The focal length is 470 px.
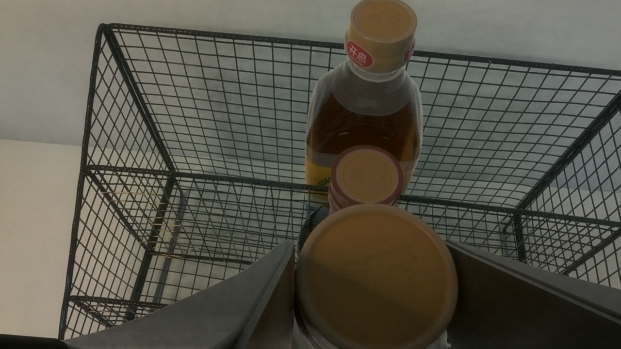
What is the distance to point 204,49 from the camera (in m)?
0.397

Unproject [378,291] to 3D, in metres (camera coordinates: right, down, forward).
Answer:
(0.013, 0.023, 0.093)

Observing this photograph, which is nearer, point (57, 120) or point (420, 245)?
point (420, 245)

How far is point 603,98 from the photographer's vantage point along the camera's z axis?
401 millimetres

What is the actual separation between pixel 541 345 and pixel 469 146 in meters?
0.437

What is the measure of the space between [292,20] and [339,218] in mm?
292

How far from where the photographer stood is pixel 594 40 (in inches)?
13.80

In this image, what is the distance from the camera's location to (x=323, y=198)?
1.112 ft

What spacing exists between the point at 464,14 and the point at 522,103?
0.391 ft

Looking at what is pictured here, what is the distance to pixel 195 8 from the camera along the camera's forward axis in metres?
0.360

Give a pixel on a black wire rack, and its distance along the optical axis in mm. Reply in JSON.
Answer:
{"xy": [165, 202], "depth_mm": 462}

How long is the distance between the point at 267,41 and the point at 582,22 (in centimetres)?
22.7

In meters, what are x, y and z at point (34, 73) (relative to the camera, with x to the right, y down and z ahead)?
(-0.262, -0.095, 0.446)

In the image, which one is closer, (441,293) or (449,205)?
(441,293)

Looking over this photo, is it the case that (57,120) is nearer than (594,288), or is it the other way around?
(594,288)

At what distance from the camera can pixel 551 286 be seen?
0.064 m

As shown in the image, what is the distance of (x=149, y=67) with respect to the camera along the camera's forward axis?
42.3 cm

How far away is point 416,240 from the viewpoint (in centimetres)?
9.8
